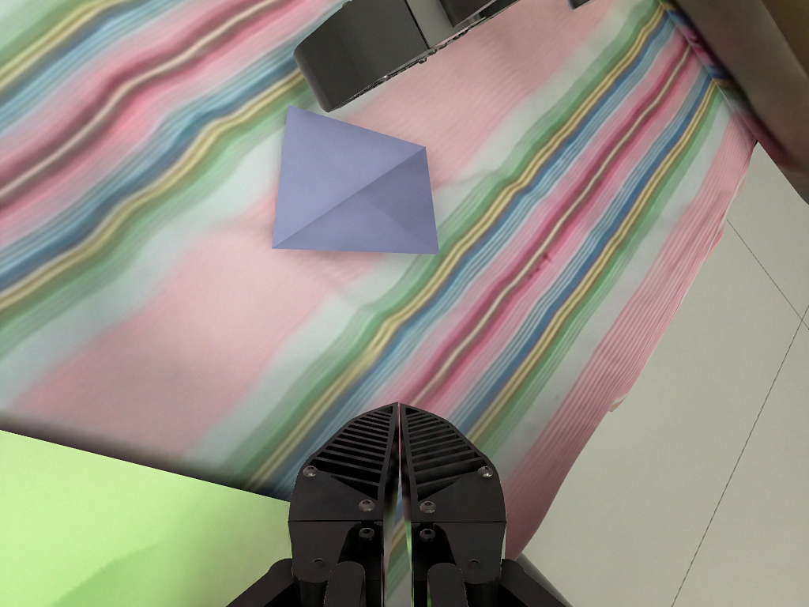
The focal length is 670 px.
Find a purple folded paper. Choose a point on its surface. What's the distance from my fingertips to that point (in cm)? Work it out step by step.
Where the fingertips would meet: pixel (399, 442), depth ≈ 21.5 cm
Purple folded paper: pixel (325, 209), depth ≈ 29.1 cm
Ahead = object depth - fingertip depth = 29.1 - 21.5 = 7.6 cm
Right of the fingertips ≈ -3.3 cm
Down from the fingertips ≈ -8.6 cm
Distance = √(ahead² + right² + down²) = √(7.6² + (-3.3)² + (-8.6)²) = 11.9 cm
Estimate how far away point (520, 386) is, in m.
0.324
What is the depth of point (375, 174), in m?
0.307
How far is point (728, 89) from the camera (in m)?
0.466
